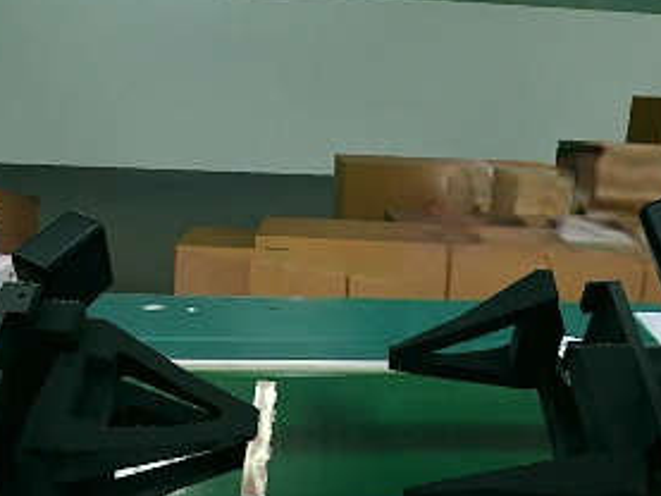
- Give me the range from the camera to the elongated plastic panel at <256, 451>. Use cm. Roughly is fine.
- Approximately 30 cm
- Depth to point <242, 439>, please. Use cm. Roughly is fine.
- Approximately 30 cm
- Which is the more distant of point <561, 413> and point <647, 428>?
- Point <561, 413>
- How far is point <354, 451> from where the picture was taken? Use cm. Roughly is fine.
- Approximately 78 cm
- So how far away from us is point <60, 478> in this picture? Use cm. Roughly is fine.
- Approximately 28 cm
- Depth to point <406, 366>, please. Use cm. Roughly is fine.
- Approximately 35 cm
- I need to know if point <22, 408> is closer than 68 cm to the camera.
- Yes
